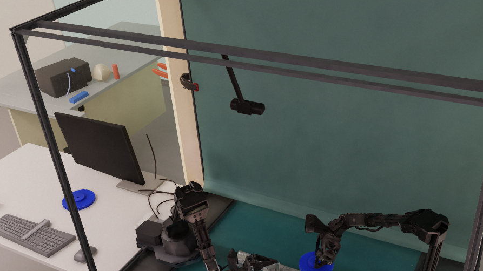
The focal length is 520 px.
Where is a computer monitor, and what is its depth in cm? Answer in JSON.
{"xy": [106, 152], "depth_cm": 251.5}
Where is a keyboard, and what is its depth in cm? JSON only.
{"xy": [11, 230], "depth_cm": 230.2}
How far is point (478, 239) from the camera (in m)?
1.02
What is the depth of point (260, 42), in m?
1.90
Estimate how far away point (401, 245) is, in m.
2.04
